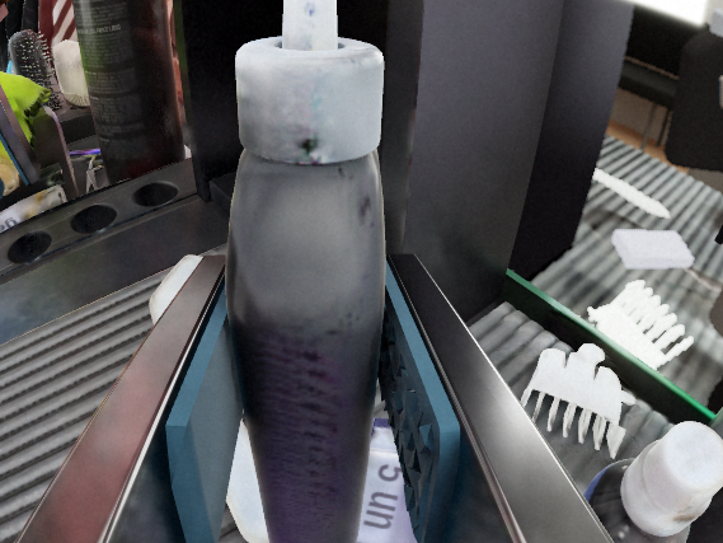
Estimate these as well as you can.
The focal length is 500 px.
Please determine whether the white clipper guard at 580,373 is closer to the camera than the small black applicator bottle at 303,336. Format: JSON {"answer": false}
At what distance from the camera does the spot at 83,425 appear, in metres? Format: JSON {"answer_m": 0.200}
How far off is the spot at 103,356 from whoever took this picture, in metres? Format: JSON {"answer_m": 0.233}
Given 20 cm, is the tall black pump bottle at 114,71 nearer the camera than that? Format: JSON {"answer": false}
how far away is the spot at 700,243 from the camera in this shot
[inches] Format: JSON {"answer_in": 6.6}
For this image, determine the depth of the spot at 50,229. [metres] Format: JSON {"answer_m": 0.332}
